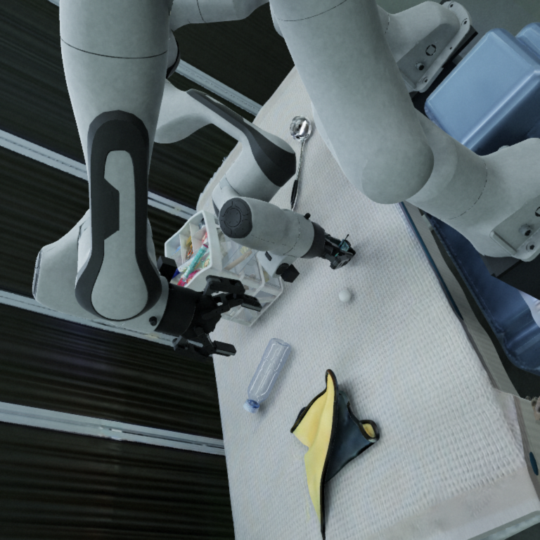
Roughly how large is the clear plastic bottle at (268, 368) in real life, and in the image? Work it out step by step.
Real span ≈ 17.2 cm
Edge pixels: (250, 406), (283, 340)
Apparent span = √((283 − 250)² + (406 − 340)²) = 74 px
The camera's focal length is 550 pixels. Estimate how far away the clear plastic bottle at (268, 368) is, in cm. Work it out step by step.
Distance from the camera = focal length × real span / apparent span = 550 × 17.2 / 74 = 127.8 cm
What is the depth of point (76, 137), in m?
2.039
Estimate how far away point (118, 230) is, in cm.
60.1
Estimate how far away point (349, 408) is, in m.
1.057
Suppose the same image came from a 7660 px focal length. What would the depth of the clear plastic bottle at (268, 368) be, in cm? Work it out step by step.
Distance from the camera = focal length × real span / apparent span = 7660 × 17.2 / 74 = 1780.4 cm
